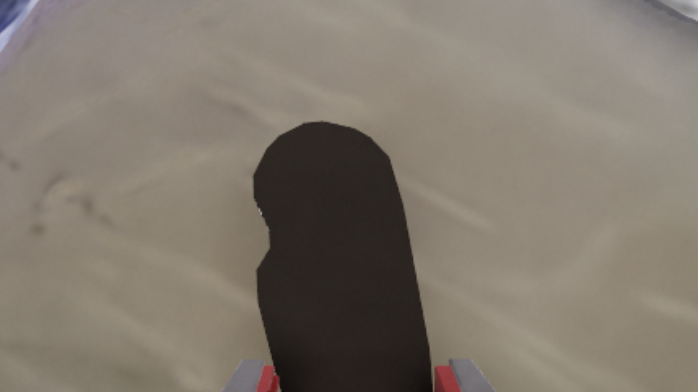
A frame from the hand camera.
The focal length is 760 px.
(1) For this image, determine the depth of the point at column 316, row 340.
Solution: 16.6 cm or so.
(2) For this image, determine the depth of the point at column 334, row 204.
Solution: 18.4 cm or so.
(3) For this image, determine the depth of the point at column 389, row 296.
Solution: 17.1 cm or so.
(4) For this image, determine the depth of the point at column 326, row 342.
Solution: 16.6 cm or so.
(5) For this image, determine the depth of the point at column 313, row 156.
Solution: 19.1 cm or so.
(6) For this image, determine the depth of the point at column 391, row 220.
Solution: 18.1 cm or so.
